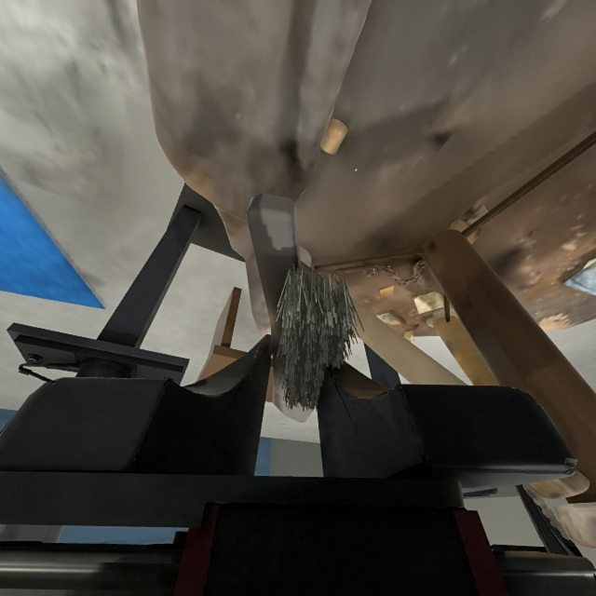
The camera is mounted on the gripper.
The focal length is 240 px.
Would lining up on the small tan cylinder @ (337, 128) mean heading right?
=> yes
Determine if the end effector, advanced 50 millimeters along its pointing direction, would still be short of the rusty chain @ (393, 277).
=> yes
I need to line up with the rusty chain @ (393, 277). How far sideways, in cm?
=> 10.7 centimeters right
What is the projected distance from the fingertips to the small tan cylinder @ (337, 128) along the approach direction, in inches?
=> 4.2 inches
